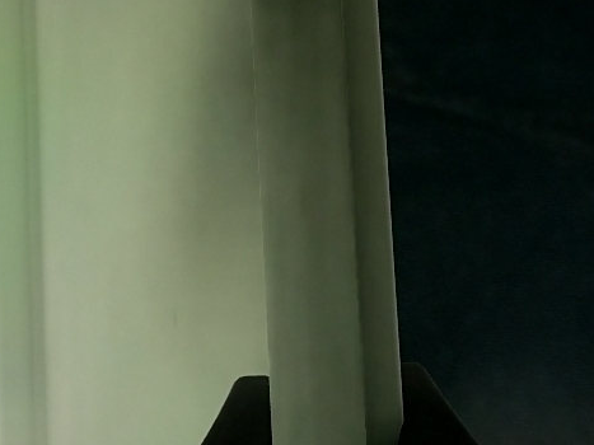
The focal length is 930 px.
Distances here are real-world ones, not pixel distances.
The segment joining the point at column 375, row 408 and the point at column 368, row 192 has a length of 2.1 cm.
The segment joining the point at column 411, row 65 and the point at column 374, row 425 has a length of 24.8 cm.
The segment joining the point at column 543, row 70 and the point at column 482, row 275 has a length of 7.2 cm.
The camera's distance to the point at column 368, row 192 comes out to 9.2 cm.
